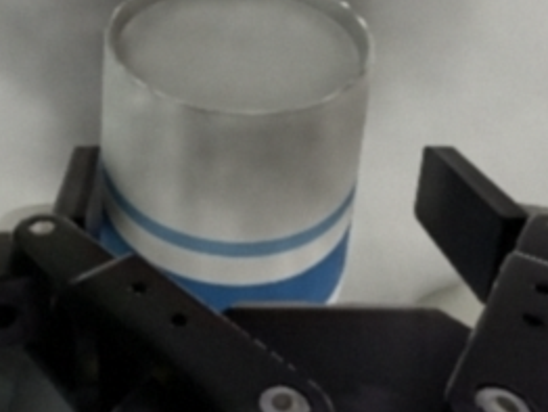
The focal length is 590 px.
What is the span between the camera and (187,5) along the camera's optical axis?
0.464 ft

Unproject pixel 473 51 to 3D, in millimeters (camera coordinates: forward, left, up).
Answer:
(185, -58, 48)

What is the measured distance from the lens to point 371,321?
101mm

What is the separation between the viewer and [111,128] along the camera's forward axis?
0.13 metres

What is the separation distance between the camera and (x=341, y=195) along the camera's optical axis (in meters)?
0.14

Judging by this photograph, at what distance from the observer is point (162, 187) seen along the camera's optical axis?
0.12 meters

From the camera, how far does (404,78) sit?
0.627 ft

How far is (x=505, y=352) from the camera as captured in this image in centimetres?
8.8

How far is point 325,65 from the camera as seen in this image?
0.13m

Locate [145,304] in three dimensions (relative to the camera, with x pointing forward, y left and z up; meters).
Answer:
(0.087, 0.019, -0.013)

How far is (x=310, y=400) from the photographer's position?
3.03 inches

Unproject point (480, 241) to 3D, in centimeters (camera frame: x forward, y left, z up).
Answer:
(14.2, -4.3, -0.5)
